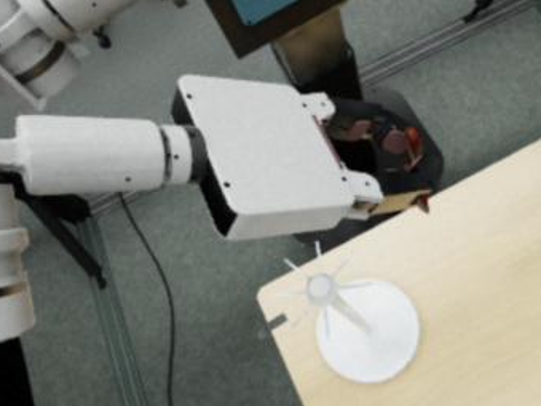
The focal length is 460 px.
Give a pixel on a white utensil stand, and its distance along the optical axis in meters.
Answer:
(358,341), 0.872 meters

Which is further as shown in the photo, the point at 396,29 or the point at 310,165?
the point at 396,29

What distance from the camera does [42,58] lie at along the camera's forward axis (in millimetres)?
732

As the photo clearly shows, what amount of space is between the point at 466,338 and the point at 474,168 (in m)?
0.912

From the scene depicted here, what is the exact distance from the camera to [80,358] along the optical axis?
177.4 cm

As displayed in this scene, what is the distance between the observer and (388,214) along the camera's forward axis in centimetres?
133.6

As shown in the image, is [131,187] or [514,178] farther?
[514,178]

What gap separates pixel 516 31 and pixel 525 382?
146.0 cm

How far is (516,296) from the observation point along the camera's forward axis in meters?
0.817

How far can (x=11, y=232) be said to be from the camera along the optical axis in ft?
1.048

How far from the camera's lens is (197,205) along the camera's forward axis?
1.866 meters

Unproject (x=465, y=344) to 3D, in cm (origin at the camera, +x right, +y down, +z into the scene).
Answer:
(37.8, 27.3, 81.5)

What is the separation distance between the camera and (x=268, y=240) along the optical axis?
171.4 cm

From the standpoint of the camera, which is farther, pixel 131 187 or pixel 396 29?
pixel 396 29

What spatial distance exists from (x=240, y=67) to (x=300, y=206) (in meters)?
1.766

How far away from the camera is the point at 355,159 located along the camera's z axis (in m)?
1.281

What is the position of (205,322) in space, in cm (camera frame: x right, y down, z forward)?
(-22.9, 43.7, 167.2)

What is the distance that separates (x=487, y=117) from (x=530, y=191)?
83.4 centimetres
